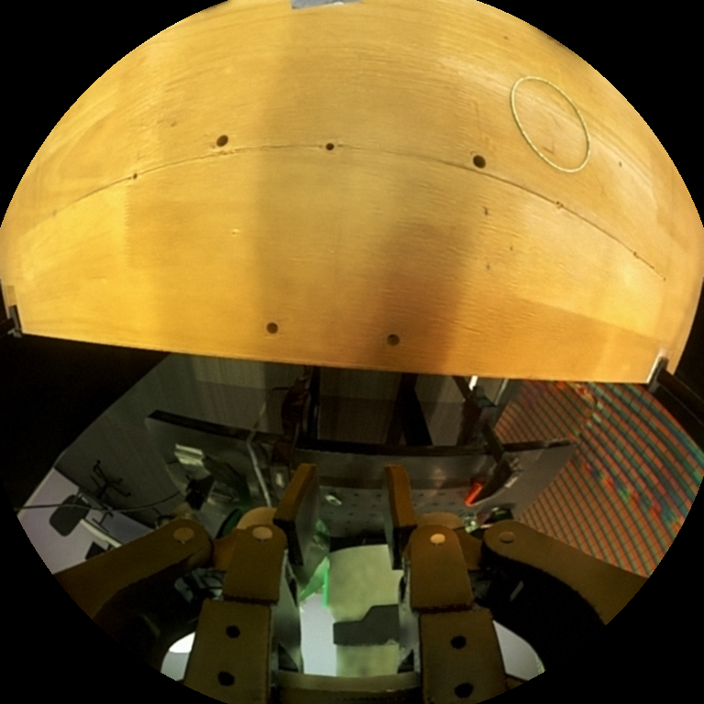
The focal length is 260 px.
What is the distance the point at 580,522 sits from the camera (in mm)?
485

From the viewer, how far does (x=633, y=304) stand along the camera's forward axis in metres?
0.148

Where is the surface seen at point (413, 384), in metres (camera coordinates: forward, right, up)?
(1.097, 0.271, -0.142)

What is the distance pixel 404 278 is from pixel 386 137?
8.9cm

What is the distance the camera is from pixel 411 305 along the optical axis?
0.519 ft

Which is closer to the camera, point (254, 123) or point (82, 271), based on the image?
point (254, 123)

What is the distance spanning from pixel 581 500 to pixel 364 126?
3.571 ft

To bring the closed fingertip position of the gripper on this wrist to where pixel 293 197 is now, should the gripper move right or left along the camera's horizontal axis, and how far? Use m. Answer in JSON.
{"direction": "left", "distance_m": 0.033}

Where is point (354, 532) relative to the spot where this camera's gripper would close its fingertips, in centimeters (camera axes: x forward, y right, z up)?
(21.9, 0.4, -20.9)

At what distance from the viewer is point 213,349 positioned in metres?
0.172

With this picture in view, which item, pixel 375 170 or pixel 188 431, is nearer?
pixel 375 170

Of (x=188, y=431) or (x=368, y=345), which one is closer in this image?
(x=368, y=345)

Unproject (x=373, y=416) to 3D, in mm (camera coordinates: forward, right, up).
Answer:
(1308, 112, -336)

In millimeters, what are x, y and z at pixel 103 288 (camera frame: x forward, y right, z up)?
(145, -218, 56)

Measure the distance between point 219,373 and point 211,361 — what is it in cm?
7.6

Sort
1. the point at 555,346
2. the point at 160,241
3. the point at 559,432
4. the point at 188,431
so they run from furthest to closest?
the point at 559,432 > the point at 188,431 > the point at 555,346 > the point at 160,241

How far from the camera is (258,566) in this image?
0.126 feet

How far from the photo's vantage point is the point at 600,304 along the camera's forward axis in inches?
5.96

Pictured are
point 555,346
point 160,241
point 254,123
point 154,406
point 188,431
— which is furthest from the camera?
point 154,406

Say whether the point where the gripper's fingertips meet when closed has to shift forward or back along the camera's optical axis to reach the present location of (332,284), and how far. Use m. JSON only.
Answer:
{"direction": "forward", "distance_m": 0.059}

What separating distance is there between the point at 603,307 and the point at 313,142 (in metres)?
0.268

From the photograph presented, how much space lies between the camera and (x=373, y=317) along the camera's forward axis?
16.2 cm

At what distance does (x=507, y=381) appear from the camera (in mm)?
1193

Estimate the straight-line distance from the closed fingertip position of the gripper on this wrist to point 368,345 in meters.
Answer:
0.098

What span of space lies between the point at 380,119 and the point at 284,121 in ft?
0.184

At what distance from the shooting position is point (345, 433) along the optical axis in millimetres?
1363

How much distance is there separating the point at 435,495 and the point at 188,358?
1.312 m
